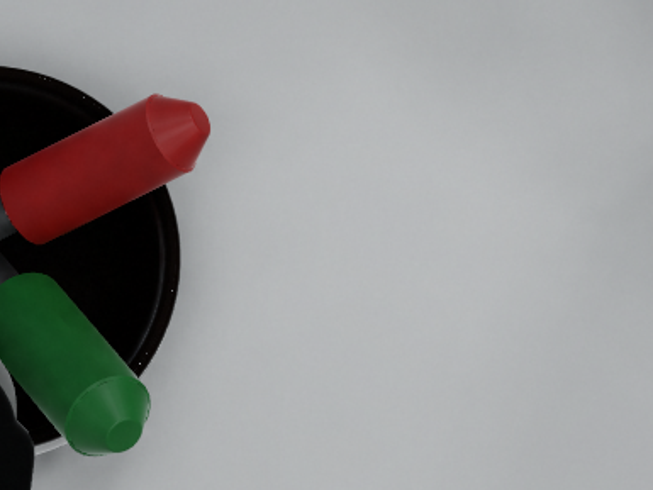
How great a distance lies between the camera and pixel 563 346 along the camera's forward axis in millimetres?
690

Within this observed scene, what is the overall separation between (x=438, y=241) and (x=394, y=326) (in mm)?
13

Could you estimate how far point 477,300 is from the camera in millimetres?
691

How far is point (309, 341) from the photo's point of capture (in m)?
0.689

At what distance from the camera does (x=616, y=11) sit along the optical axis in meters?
0.699

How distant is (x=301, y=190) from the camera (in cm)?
69.2

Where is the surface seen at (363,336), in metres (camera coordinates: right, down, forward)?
(0.005, 0.012, 0.689)

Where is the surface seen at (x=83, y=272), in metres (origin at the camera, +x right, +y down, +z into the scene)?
(-0.032, 0.004, 0.684)

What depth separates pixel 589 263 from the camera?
0.692m

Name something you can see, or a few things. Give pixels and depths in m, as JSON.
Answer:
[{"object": "red handled rod", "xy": [138, 153], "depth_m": 0.650}, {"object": "green handled rod", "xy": [16, 306], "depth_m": 0.655}]

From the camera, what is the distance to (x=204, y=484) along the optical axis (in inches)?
26.95

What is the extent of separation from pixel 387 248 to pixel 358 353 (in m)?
0.015

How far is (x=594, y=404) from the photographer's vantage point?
0.689m
